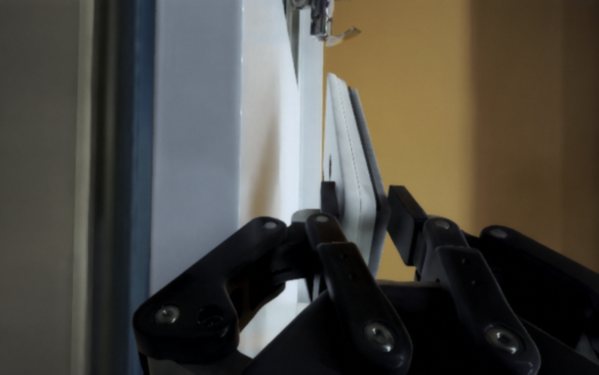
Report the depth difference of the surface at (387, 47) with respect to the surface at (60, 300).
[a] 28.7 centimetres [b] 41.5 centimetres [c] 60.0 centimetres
c
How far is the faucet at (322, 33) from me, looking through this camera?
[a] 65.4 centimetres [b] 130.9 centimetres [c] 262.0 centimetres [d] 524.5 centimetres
a
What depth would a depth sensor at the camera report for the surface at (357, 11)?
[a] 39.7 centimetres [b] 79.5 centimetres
b
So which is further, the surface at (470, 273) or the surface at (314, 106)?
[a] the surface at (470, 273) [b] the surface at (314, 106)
b
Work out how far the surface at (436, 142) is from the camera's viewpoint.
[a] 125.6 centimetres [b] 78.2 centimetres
b
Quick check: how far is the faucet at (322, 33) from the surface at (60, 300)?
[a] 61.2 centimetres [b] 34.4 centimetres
a
